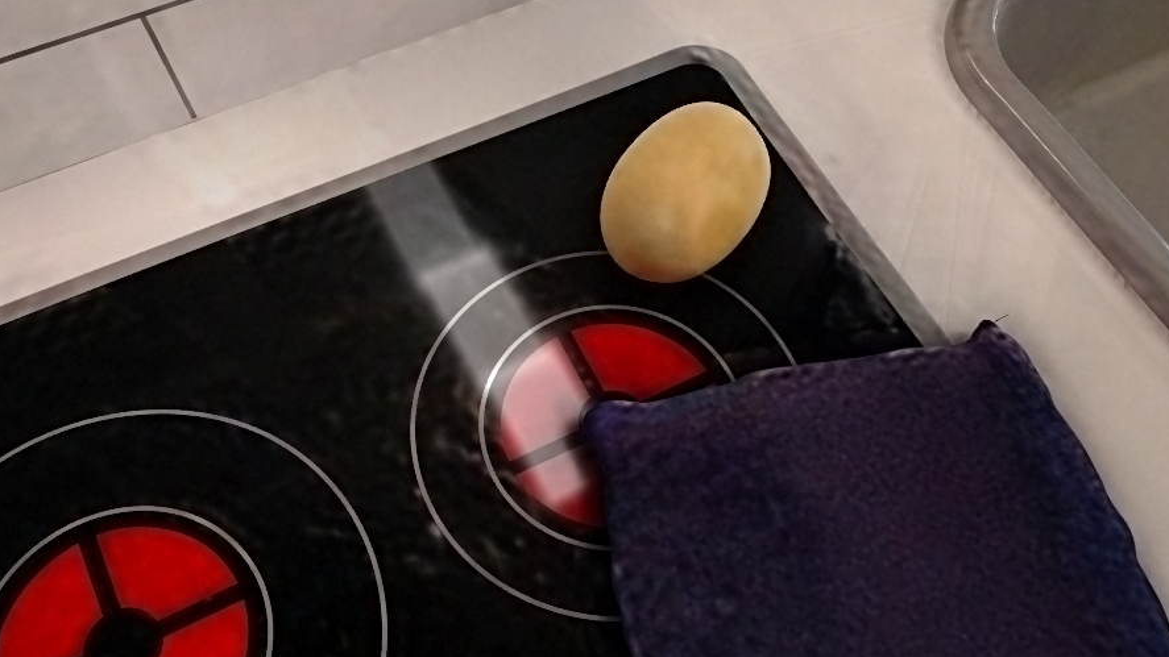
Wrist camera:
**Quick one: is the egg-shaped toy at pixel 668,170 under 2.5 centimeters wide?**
no

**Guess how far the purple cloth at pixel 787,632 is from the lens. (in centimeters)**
19.6 centimeters.

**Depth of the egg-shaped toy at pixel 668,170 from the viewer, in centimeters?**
Estimated at 21.1 centimeters.

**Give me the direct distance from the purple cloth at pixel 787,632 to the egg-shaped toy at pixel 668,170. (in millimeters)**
Roughly 98 millimeters in a straight line.

